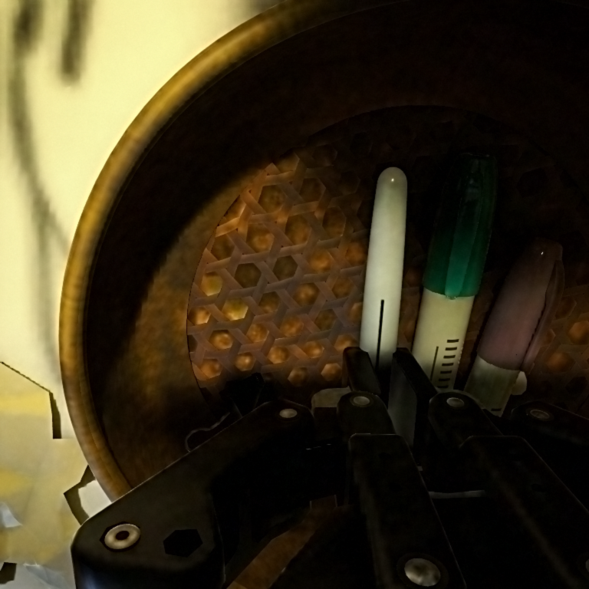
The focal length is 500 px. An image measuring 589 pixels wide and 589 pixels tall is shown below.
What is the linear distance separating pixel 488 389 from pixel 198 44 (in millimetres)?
171

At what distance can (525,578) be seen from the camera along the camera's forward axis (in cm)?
7.6

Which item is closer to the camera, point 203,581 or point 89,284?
point 203,581

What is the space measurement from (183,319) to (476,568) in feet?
0.500

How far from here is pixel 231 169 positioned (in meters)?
0.181

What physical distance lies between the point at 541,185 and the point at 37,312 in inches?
8.35

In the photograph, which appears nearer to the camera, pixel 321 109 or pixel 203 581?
pixel 203 581

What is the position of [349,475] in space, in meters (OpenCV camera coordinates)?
(0.011, 0.036, 0.099)

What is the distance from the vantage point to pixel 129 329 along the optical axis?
7.65 inches

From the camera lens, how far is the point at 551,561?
0.071 m

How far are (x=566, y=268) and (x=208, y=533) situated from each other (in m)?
0.184

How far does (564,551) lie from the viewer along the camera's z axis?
0.072 meters

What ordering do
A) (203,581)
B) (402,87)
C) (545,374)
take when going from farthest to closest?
(545,374) > (402,87) > (203,581)

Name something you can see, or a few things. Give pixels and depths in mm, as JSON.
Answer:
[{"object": "purple capped marker", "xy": [508, 322], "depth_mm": 193}, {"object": "slim marker", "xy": [392, 207], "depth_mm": 144}, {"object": "green capped marker", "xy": [438, 320], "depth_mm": 195}]

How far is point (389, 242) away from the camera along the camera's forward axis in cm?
14.7

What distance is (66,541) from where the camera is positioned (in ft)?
0.806

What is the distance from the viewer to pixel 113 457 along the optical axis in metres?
0.182

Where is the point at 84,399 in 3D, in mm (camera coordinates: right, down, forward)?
(-70, 35, 167)
